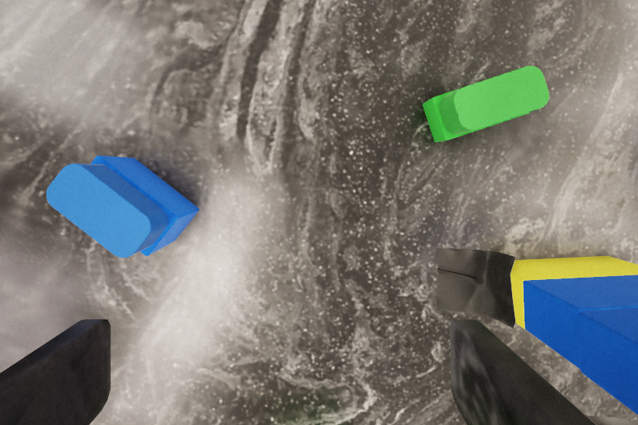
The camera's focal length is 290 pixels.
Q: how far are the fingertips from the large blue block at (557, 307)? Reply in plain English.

Straight-line range from the fingertips to the large blue block at (557, 307): 6.4 inches.

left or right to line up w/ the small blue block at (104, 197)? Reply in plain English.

Relative to the end effector, the small blue block at (104, 197) falls on the left.

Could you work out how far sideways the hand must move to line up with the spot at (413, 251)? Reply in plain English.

In the left-right direction, the spot at (413, 251) is displaced from the claw by 3.4 inches to the right.

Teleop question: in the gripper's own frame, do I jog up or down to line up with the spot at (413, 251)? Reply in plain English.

In the gripper's frame, pointing straight at the spot at (413, 251) requires the gripper to move down.

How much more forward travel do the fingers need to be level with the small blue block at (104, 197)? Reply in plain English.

To be level with the small blue block at (104, 197), the gripper must still advance 2.9 inches.

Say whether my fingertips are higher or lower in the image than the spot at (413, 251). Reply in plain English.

The fingertips are lower in the image.

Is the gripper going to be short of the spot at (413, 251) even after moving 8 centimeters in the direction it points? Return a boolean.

True

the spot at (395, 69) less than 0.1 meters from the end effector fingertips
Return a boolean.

False

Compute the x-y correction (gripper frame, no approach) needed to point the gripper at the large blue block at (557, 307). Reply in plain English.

To center the large blue block at (557, 307) on the tool axis, the gripper moves 5.6 inches to the right and 1.0 inches down.

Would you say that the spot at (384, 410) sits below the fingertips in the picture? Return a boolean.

True.

